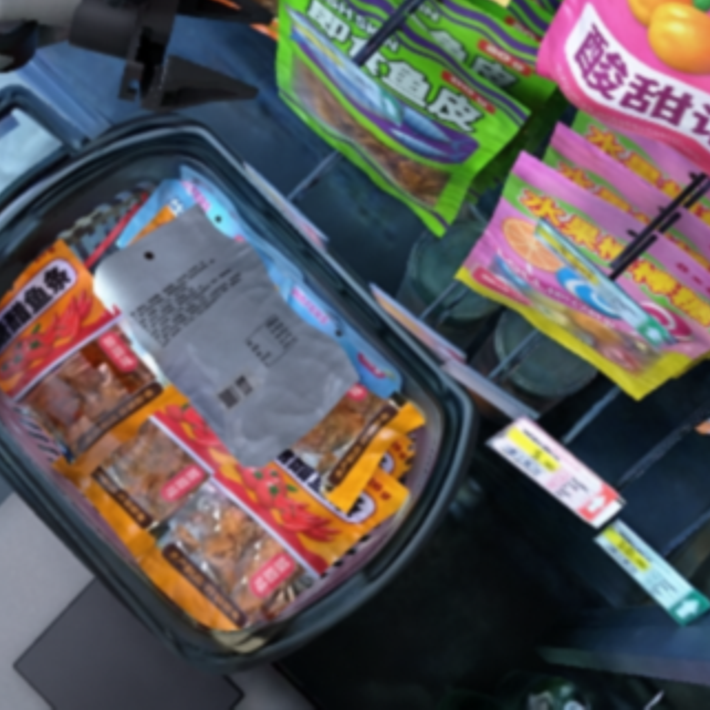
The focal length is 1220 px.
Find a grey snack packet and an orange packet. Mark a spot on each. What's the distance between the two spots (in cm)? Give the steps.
Grey snack packet: at (186, 324), depth ≈ 119.6 cm
Orange packet: at (352, 441), depth ≈ 116.6 cm
Offset across the image ≈ 19.5 cm
Depth offset = 119.6 - 116.6 = 3.0 cm
Straight-line distance = √(offset across the image² + depth offset²) = √(19.5² + 3.0²) = 19.7 cm
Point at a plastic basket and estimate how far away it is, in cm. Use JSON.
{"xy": [202, 155], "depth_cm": 119.0}
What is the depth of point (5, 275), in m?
1.210
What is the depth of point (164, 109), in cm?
93.3
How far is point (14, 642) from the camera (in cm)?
129.4
